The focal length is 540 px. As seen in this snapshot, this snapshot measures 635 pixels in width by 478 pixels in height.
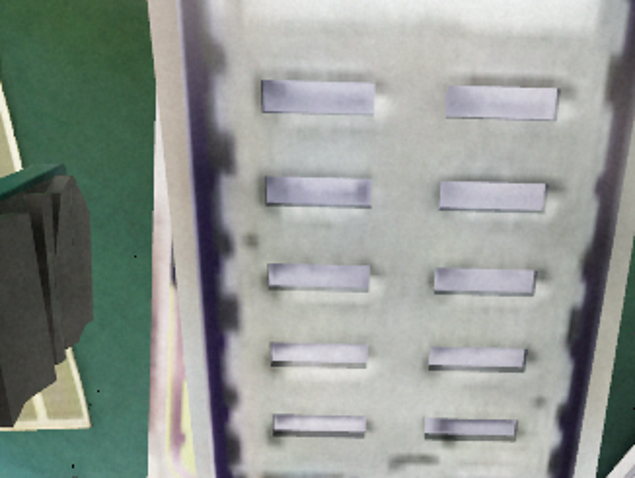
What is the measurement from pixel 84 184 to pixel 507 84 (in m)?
0.21

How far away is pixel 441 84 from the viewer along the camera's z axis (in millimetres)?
85

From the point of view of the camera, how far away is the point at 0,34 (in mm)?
224

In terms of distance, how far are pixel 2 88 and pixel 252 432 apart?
19.3 cm

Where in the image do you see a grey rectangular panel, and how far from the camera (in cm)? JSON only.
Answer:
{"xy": [400, 131], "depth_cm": 8.9}

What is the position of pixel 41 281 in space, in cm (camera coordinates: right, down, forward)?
(-3.3, 0.5, 7.2)

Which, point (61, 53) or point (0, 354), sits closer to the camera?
point (0, 354)

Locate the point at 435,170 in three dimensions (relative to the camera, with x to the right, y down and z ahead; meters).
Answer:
(0.021, -0.012, 0.091)

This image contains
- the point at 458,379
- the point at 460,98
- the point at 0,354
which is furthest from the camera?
the point at 458,379

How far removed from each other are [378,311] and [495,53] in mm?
52

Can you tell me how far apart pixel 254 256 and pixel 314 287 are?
0.01m

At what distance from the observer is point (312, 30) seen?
0.274 ft

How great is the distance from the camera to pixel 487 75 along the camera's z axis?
0.08m

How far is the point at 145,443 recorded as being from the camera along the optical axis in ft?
0.95

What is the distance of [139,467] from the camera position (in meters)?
0.30

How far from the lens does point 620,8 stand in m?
0.08

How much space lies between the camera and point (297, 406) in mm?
115
